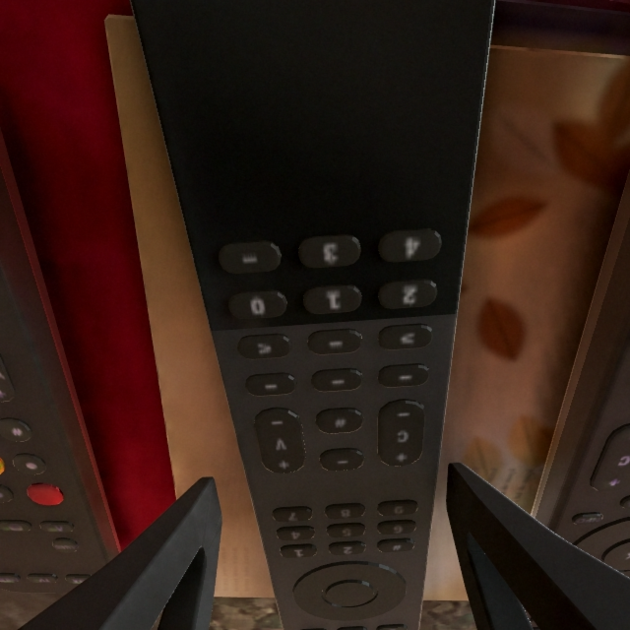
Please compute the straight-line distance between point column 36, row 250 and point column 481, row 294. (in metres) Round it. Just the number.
0.09
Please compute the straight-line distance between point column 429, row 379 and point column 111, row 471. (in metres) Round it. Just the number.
0.10
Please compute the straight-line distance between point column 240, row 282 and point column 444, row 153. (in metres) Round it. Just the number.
0.04
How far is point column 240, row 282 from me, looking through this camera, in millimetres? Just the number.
71
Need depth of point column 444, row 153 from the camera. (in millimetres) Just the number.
60
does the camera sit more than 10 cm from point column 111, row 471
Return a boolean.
true
